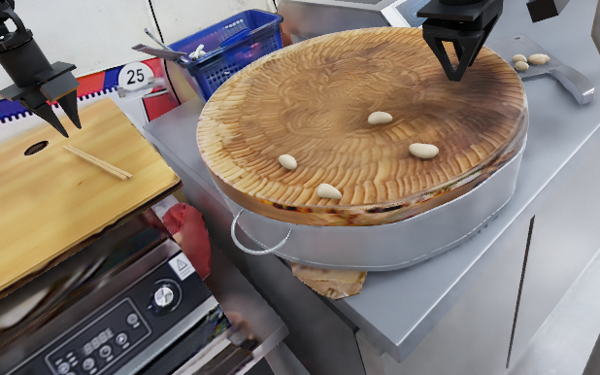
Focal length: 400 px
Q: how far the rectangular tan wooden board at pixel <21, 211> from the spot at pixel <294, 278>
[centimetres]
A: 45.2 centimetres
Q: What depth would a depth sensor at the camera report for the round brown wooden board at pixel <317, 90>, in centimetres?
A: 63.9 centimetres
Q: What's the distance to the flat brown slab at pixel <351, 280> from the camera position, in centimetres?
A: 51.7 centimetres
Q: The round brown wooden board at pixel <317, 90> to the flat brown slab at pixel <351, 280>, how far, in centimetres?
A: 30.2 centimetres
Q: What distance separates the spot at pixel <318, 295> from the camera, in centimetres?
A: 56.2 centimetres
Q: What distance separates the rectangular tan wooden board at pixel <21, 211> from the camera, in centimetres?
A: 63.5 centimetres
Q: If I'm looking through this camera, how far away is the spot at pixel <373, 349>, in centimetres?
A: 49.9 centimetres
